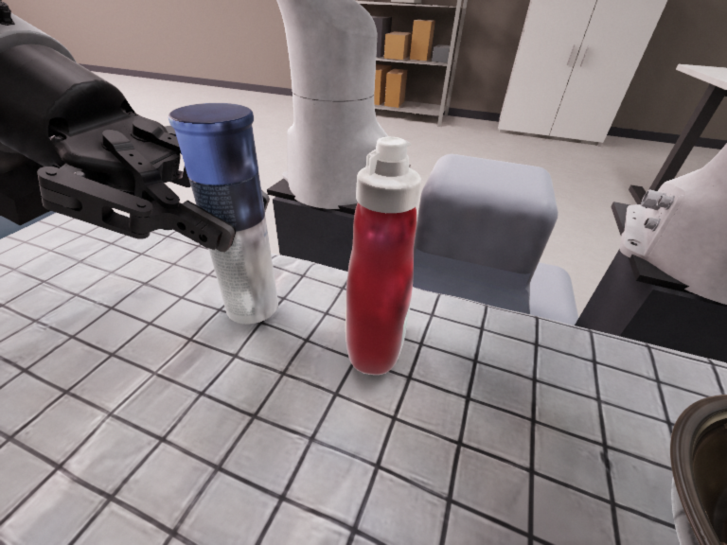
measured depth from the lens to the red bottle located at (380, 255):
21.6cm
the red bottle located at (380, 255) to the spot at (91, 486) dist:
22.7cm
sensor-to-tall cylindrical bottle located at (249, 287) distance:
28.2cm
